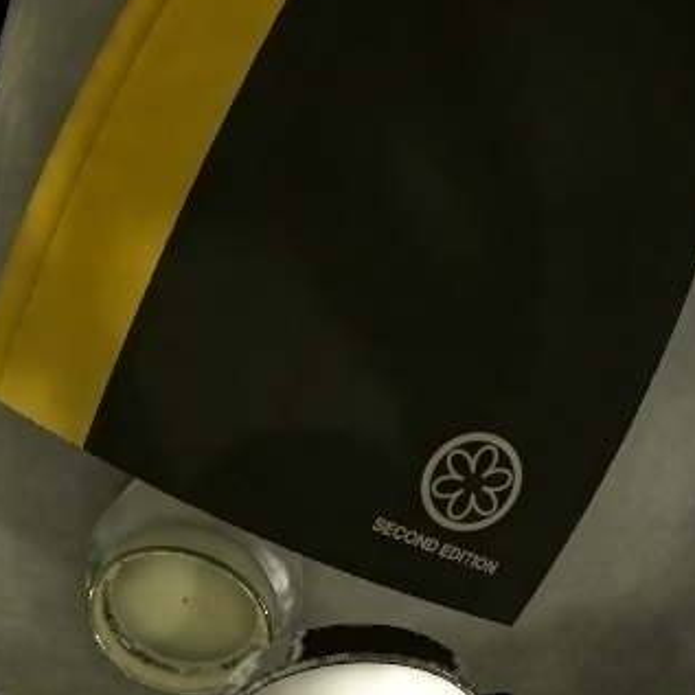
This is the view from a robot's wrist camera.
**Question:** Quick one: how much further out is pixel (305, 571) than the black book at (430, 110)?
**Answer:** The gap is 4.2 inches.

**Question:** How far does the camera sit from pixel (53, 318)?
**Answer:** Close to 4.8 inches.

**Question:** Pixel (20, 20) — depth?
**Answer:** Maybe 7.3 inches.

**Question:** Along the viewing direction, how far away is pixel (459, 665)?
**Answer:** Pixel (459, 665) sits about 4.5 inches away.

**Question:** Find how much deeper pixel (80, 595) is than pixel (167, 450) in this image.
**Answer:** Depth difference is 3.7 inches.

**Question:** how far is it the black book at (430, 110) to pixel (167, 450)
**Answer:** 3.9 inches

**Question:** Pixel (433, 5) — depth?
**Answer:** Roughly 4.6 inches from the viewpoint.

